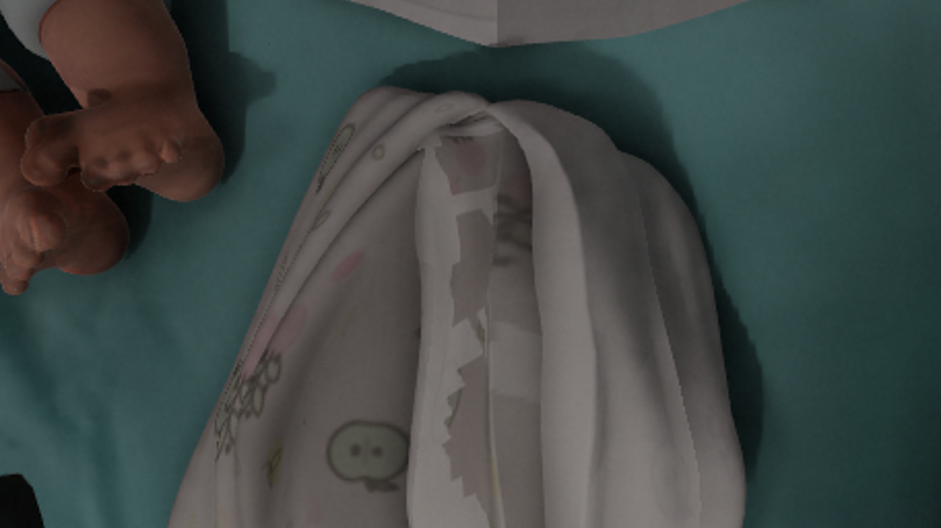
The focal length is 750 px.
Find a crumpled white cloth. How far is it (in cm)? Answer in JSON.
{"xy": [525, 394], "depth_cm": 17.3}
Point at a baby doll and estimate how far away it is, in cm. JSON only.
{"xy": [11, 180], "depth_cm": 22.2}
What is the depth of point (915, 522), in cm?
20.4
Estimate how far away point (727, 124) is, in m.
0.215
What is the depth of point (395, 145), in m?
0.197
